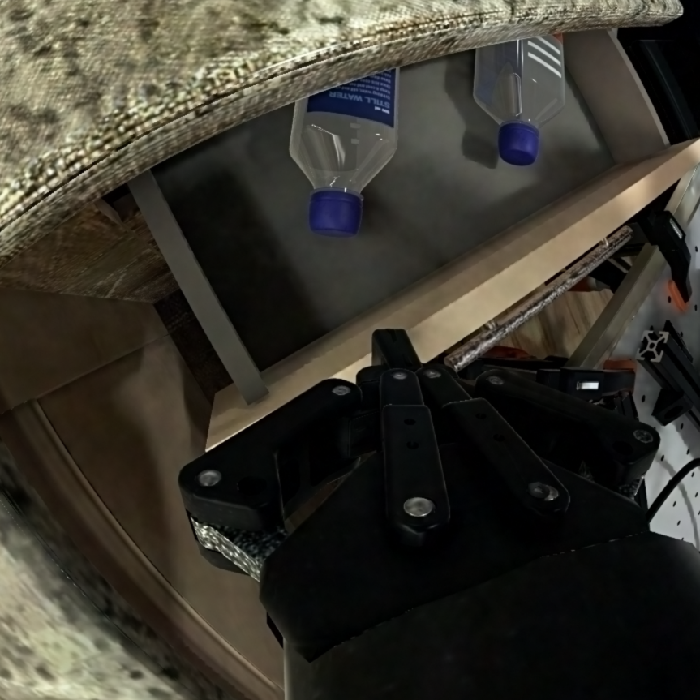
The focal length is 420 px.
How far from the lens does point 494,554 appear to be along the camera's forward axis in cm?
6.8

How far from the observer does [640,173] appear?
9.68 inches

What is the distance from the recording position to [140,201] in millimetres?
170

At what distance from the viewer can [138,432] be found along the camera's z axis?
1.130 feet

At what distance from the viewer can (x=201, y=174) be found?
23.6cm

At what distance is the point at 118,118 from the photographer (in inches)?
4.24

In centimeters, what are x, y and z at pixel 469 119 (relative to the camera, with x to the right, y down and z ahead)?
(9.5, -17.8, 28.4)

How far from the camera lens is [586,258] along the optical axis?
268 mm

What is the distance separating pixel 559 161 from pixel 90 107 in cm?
35.2

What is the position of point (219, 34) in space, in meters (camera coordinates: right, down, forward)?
(-0.045, -0.111, 0.113)

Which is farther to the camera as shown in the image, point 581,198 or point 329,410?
point 581,198

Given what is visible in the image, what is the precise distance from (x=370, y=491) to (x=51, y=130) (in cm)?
14.7

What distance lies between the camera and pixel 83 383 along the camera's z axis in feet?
0.917

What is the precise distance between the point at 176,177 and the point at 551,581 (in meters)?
0.269

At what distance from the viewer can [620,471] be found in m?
0.087

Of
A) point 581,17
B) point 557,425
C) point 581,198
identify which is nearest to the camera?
point 557,425

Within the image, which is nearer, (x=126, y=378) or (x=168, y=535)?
(x=168, y=535)

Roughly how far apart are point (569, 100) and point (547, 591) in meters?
0.424

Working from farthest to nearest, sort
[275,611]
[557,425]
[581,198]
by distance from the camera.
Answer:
[581,198] → [557,425] → [275,611]

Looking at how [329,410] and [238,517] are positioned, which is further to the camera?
[329,410]

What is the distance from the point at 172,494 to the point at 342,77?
0.347 m

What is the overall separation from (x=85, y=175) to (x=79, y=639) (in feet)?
0.592

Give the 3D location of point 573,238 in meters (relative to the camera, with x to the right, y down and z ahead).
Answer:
(0.128, -0.062, 0.210)
